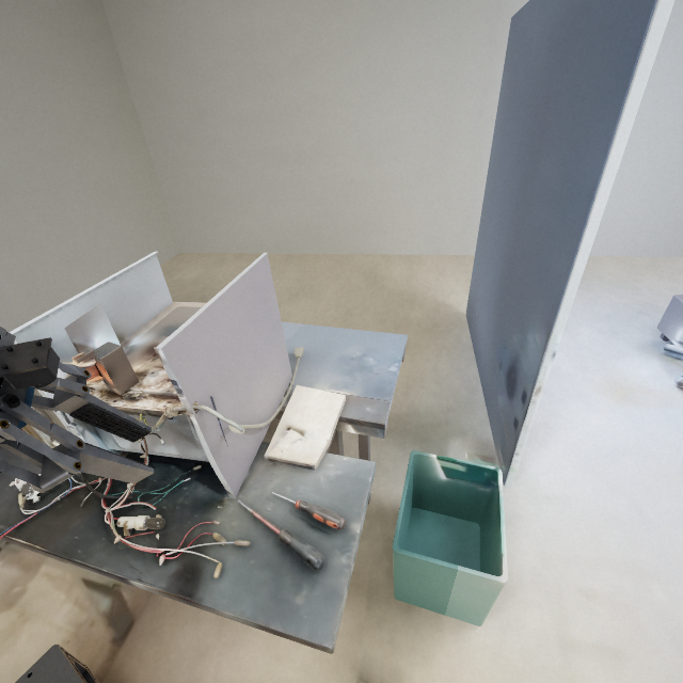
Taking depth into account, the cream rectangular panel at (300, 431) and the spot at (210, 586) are 29 centimeters apart.
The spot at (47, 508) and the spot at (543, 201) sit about 153 centimeters from each other.
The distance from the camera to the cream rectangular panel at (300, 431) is 73 centimeters.
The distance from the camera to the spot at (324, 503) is 61 centimeters.
